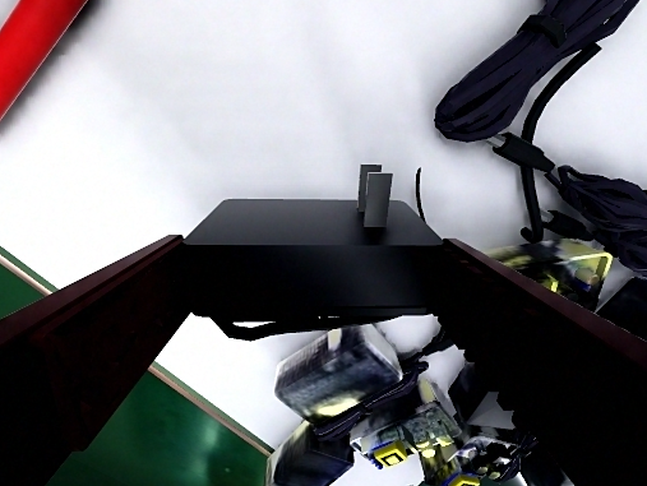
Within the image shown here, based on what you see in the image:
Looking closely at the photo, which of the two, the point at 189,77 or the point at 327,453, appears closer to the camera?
the point at 189,77

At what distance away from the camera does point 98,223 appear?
0.134 metres

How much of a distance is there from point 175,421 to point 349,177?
183.8 centimetres

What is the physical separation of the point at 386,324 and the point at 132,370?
0.142m

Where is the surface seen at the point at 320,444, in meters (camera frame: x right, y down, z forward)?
(-0.002, 0.141, 0.189)

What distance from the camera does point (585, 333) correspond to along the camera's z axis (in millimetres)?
38

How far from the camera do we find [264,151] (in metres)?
0.122

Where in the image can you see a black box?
(332,268)

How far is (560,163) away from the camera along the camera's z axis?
0.423 ft

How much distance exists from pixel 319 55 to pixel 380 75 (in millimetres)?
26

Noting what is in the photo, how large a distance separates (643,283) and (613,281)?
0.012 m

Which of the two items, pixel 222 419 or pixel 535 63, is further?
pixel 222 419

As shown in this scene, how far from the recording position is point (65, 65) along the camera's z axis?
10.5cm

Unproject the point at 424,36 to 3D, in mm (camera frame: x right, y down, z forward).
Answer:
(39, -80, 105)

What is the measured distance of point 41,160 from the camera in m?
0.120

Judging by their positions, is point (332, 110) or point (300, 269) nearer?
point (300, 269)

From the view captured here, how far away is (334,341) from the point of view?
6.12 inches

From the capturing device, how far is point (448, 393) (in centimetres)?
19.3
